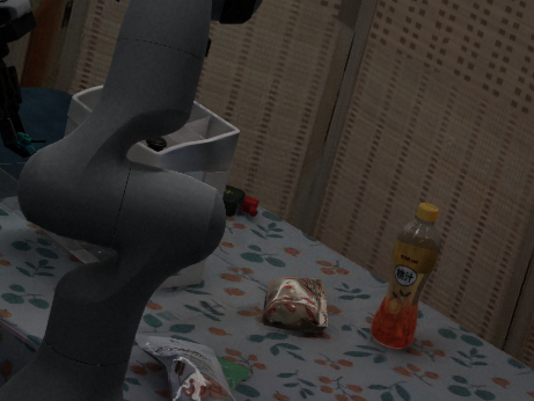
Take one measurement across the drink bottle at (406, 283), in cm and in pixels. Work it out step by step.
True size ≈ 19.8 cm
Edge pixels: (389, 346), (425, 220)
Size in pixels = √((425 - 389)² + (346 - 220)²) = 131 px
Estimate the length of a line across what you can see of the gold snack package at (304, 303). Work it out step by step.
True size ≈ 9.4 cm
Edge pixels: (264, 302), (326, 305)
Size in pixels = √((326 - 264)² + (305 - 302)²) = 62 px
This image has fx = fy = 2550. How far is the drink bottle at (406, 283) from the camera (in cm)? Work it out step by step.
Distance = focal length · true size / size in pixels = 2550 · 19.8 / 131 = 385.4 cm
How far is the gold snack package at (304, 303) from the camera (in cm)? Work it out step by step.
Distance = focal length · true size / size in pixels = 2550 · 9.4 / 62 = 386.6 cm
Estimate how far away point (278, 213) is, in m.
4.444
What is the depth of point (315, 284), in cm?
382.9
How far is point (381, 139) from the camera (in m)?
4.273
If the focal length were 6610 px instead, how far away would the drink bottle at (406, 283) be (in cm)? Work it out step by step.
Distance = focal length · true size / size in pixels = 6610 · 19.8 / 131 = 999.1 cm
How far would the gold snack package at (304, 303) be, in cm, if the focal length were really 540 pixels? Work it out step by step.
Distance = focal length · true size / size in pixels = 540 · 9.4 / 62 = 81.9 cm
